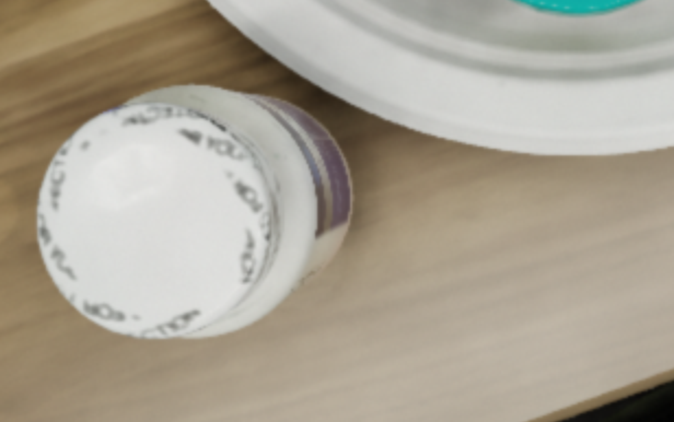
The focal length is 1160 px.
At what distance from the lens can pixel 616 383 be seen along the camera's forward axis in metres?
0.264

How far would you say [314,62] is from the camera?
0.249 metres

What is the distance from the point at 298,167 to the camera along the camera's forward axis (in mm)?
208

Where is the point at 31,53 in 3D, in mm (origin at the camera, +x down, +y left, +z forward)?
(-37, 72, 279)

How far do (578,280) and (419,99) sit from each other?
0.058 meters

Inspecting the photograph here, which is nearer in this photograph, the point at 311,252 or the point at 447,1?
the point at 311,252

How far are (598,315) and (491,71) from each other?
63 mm

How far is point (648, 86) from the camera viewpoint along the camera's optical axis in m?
0.238

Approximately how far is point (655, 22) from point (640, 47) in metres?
0.012

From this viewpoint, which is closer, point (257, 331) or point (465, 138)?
point (465, 138)

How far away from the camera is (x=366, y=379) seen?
0.893 ft

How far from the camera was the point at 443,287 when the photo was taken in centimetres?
26.8

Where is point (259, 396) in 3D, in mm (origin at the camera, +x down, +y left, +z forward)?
(44, 18, 276)

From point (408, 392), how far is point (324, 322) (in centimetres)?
2.5

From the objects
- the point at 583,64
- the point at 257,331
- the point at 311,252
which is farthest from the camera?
the point at 257,331

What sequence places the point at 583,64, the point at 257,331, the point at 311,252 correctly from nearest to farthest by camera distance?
the point at 311,252, the point at 583,64, the point at 257,331

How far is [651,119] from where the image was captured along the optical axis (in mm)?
237

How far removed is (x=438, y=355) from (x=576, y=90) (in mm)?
71

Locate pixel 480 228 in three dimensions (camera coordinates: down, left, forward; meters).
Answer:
(0.004, -0.033, 0.266)

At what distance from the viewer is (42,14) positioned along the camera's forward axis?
10.93 inches

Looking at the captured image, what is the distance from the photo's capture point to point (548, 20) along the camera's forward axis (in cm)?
25.9

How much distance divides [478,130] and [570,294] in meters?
0.048
